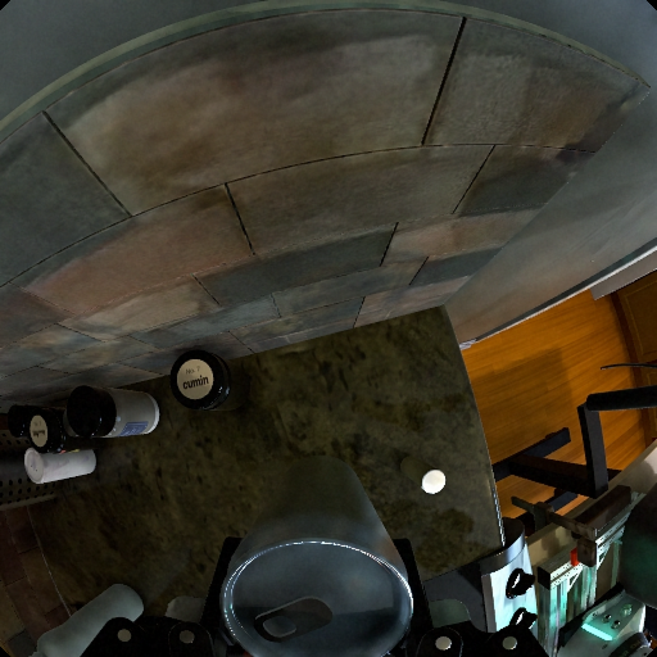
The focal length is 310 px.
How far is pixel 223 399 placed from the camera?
238 millimetres

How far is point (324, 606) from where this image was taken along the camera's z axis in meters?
0.063

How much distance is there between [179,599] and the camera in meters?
0.064

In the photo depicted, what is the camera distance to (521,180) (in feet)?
0.386

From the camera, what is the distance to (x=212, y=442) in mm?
296

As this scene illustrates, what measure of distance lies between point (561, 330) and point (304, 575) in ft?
5.565

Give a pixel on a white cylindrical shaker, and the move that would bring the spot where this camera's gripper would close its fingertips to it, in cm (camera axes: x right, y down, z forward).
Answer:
(85, 458), offset (-27.5, 6.6, 16.5)

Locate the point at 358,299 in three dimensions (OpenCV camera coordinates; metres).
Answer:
(0.023, -0.022, 0.236)

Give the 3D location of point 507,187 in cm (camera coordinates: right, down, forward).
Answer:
(8.5, -6.7, 12.3)

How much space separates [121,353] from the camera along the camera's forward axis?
20.3 cm

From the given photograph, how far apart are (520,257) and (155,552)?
20.17 inches

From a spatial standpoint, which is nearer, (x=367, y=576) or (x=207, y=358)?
(x=367, y=576)

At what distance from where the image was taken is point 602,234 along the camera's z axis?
0.257m

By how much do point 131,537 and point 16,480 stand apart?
15.2 cm

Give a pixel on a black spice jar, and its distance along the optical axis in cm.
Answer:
(42, 426), 20.3 cm

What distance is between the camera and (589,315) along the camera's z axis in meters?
1.310

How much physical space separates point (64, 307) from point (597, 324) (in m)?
2.004

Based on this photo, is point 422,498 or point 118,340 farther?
point 422,498

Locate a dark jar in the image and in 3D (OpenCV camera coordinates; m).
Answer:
(235, 384), at (-0.078, 0.047, 0.254)

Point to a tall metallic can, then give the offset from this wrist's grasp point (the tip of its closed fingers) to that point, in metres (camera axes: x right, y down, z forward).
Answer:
(330, 599), offset (0.004, -0.007, -0.034)

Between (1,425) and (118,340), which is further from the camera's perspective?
(1,425)
